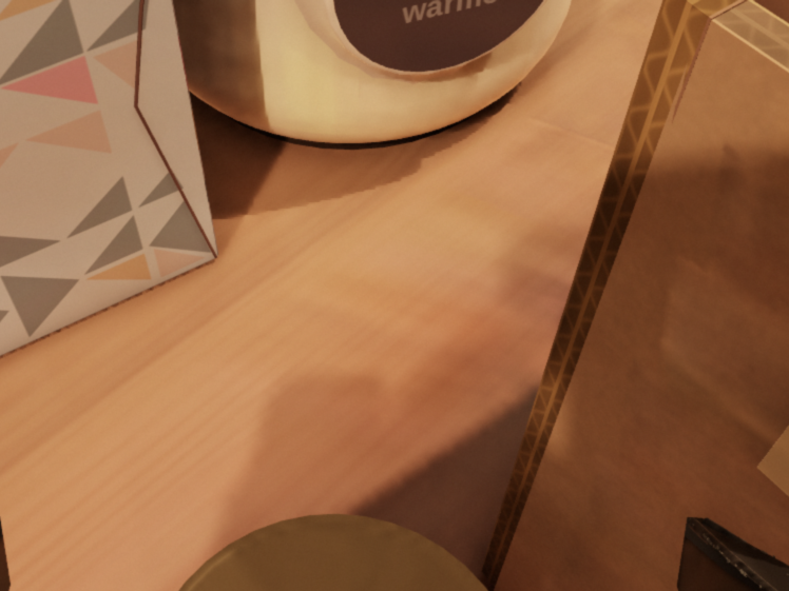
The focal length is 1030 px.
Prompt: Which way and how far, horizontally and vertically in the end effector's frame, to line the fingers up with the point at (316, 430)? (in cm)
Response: left by 0.9; down by 4.9

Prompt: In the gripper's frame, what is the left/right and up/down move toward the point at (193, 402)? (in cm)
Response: left by 4.3; down by 4.5

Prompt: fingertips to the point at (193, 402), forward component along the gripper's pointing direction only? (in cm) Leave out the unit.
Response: 14.6

